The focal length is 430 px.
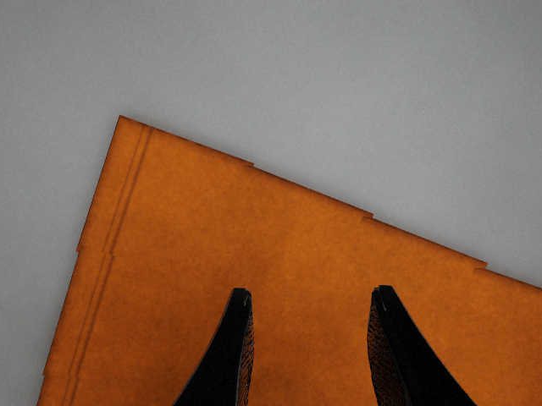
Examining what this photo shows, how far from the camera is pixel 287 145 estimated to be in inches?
9.49

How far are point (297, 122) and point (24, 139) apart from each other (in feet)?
0.49

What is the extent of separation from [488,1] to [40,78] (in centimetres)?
24.6

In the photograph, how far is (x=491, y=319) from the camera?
24.4 cm

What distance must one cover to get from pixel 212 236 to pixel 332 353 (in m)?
0.10

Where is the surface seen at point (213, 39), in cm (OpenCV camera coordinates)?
(-3.1, -8.8, 23.6)

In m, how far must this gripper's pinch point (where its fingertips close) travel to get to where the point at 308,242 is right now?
0.11

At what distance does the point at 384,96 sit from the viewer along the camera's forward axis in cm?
23.7

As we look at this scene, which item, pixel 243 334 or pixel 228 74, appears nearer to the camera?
pixel 243 334

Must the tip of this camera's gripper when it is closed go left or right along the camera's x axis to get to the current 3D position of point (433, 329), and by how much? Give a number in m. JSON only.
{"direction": "right", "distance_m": 0.080}

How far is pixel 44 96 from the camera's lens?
24.1 centimetres

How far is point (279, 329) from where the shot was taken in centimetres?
24.7

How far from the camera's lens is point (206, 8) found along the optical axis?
23.4 cm

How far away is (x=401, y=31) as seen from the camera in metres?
0.23

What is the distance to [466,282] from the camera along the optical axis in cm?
24.2

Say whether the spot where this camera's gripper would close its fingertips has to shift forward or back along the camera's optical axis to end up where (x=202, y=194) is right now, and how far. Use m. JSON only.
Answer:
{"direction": "forward", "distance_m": 0.106}

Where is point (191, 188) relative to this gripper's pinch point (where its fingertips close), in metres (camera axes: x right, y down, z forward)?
(-0.056, -0.040, 0.105)

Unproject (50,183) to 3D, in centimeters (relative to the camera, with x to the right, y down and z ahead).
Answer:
(-12.2, -1.1, 24.6)

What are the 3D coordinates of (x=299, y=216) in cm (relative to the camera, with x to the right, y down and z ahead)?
(1.6, 0.8, 24.0)

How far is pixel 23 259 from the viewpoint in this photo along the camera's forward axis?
251mm

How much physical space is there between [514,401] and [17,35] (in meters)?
0.35

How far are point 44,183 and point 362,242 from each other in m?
0.18

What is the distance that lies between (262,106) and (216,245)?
8.1cm

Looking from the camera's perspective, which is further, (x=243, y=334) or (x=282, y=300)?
(x=282, y=300)

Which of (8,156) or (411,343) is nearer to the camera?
(411,343)
